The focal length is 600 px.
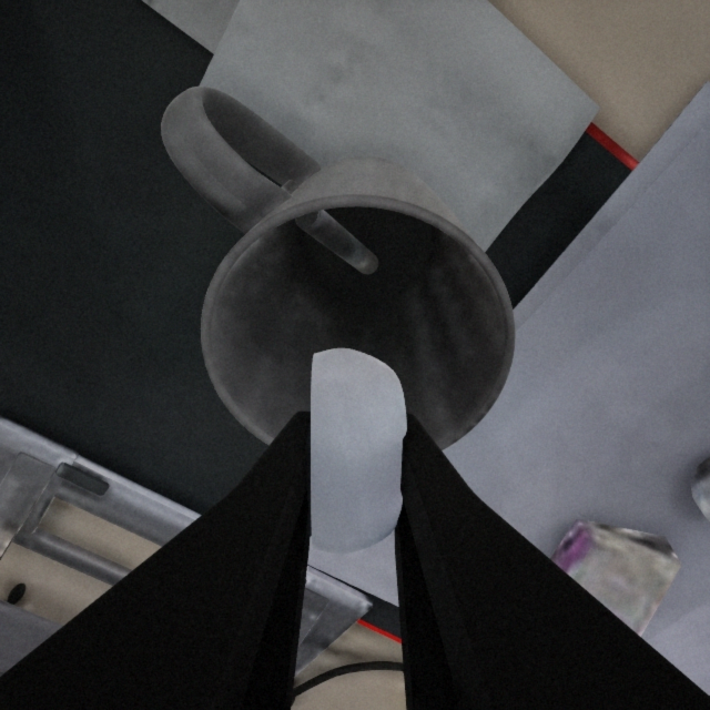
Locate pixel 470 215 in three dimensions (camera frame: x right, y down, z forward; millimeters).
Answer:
(47, -56, 243)

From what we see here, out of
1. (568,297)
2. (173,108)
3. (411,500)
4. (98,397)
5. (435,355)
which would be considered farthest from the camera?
(98,397)

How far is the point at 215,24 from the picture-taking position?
21.2 cm

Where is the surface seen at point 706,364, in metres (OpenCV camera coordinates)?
(0.160, 0.004, 0.274)

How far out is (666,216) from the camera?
24.2cm

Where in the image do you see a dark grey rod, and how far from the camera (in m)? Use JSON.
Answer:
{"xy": [328, 233], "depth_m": 0.195}

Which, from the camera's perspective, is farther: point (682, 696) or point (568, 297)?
point (568, 297)

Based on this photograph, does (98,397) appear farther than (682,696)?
Yes

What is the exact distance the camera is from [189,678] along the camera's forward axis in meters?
0.048

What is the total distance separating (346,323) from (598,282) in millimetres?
109

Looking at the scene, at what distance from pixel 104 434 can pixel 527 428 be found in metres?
0.209

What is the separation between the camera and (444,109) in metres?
0.223

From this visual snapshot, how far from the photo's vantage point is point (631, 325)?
26.5cm

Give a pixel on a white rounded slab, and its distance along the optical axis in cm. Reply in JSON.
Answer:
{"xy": [351, 419], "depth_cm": 9.5}

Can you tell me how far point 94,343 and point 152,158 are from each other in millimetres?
91

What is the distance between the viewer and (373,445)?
96mm

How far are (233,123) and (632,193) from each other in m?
0.157

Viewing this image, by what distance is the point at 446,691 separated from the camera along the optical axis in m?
0.090

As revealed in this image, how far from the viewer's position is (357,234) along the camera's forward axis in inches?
9.63
